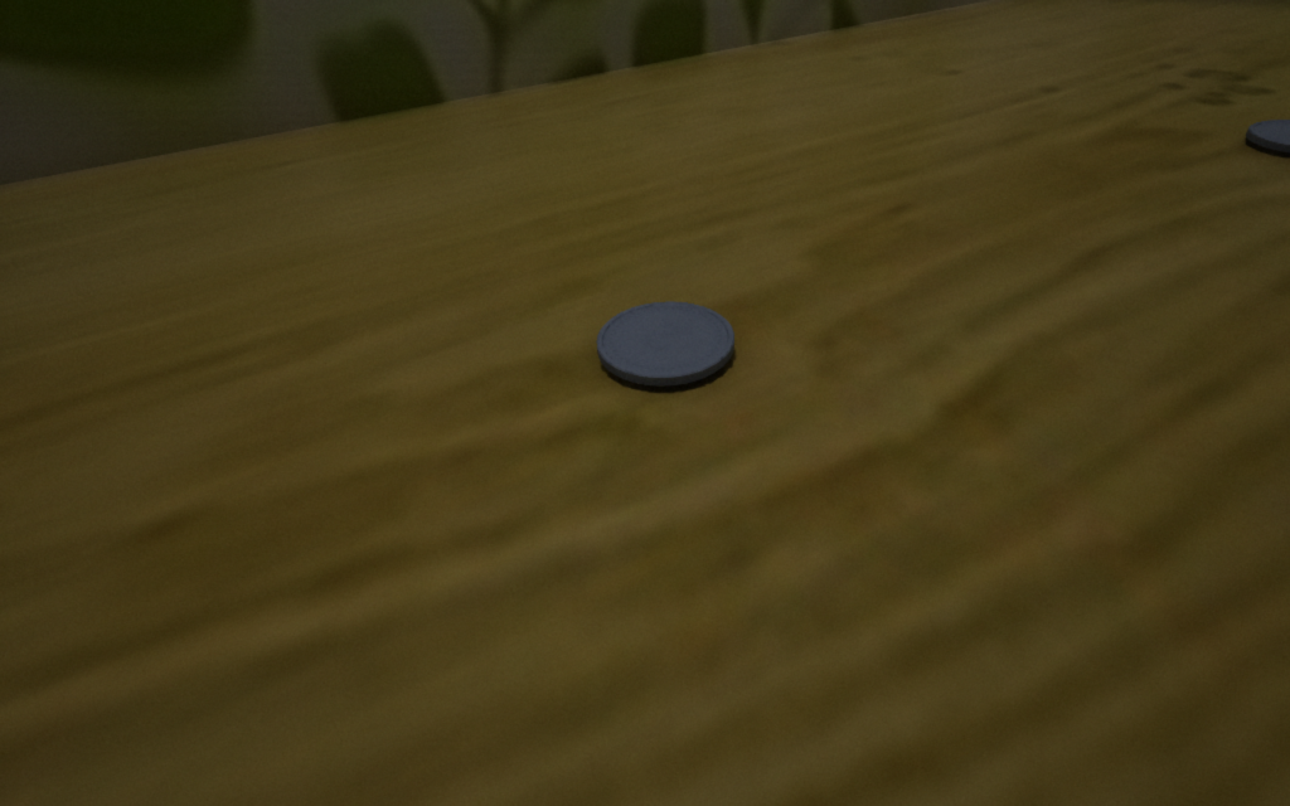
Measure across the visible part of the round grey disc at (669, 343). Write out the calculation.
Physical size ≈ 1.9 cm
Endpoints: (597, 350), (734, 337)
Apparent size = √((734 − 597)² + (350 − 337)²) = 138 px
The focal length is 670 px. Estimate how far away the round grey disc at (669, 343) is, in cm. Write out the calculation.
Depth = focal length × physical size / apparent size = 670 × 1.9 / 138 = 9.2 cm
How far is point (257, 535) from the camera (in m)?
0.07
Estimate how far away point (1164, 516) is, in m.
0.07
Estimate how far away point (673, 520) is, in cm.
7.1
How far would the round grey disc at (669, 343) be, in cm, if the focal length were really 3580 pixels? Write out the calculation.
Depth = focal length × physical size / apparent size = 3580 × 1.9 / 138 = 49.3 cm
